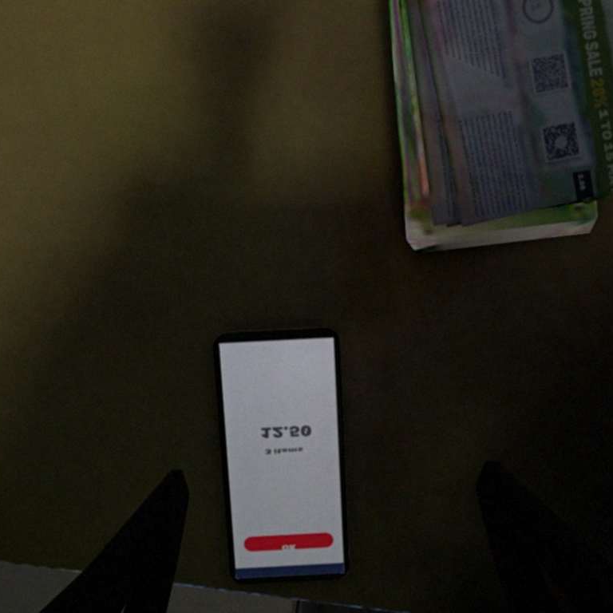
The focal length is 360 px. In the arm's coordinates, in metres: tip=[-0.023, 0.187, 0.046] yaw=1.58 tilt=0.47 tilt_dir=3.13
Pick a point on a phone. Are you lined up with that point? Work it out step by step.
Phone: at (267, 531)
Going straight down, the gripper lands at: (319, 378)
Offset right in the image ~ -0.032 m
Offset up in the image ~ -0.097 m
Image right, in the arm's axes = (cos(yaw), sin(yaw)) = (cos(1.58), sin(1.58)) = (-0.009, 1.000)
Image up, in the arm's axes = (-sin(yaw), cos(yaw)) = (-1.000, -0.009)
Move = offset right * image right + offset up * image up = -0.032 * (-0.009, 1.000) + (-0.097) * (-1.000, -0.009) = (0.097, -0.031) m
Goal = tip + move = (-0.023, 0.187) + (0.097, -0.031) = (0.074, 0.156) m
Distance to move = sqrt(0.097**2 + (-0.031)**2) = 0.102 m
Lined up (within 0.02 m)? 0.102 >= 0.02, so no
